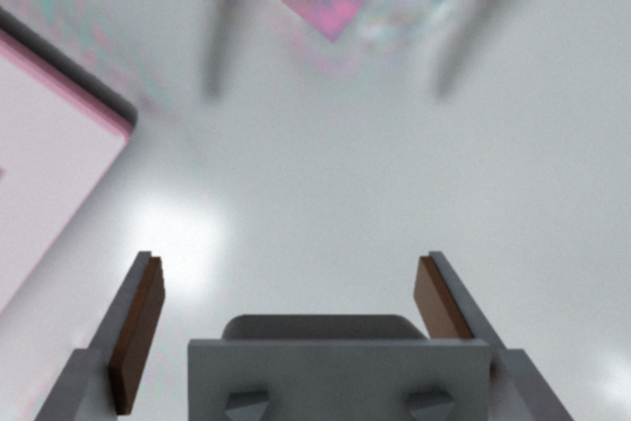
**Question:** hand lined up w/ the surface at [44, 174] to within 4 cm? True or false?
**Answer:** False

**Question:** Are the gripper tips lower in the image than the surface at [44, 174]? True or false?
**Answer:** True

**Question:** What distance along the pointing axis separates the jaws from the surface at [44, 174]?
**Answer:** 52 mm

